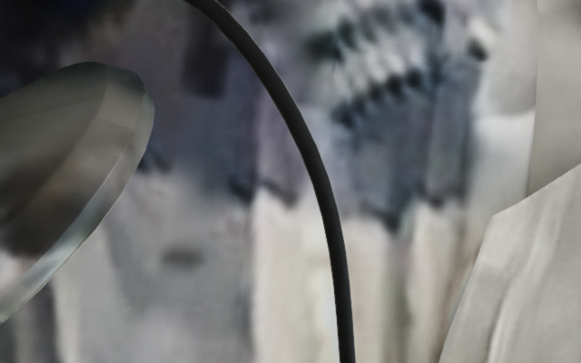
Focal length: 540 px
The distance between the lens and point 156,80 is 228 millimetres.
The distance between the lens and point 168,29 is 230 millimetres.
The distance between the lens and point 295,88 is 229 millimetres.
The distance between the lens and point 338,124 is 227 millimetres.
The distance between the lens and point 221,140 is 229 millimetres.
